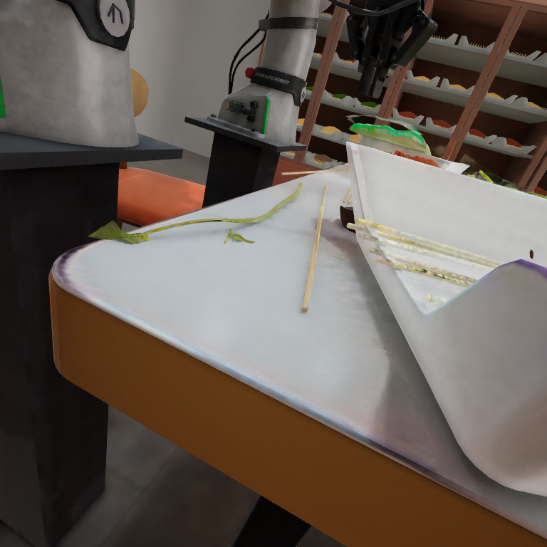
the leafy green stalk at (108, 231) or the point at (515, 422) in front - The point at (515, 422)
depth order the point at (77, 177) vs the beige wooden skewer at (305, 303) - farther - The point at (77, 177)
the point at (74, 470) distance to camera - 0.573 m
range to the point at (53, 515) - 0.568 m
the point at (246, 193) depth - 0.823 m
camera range to the point at (291, 105) - 0.762 m
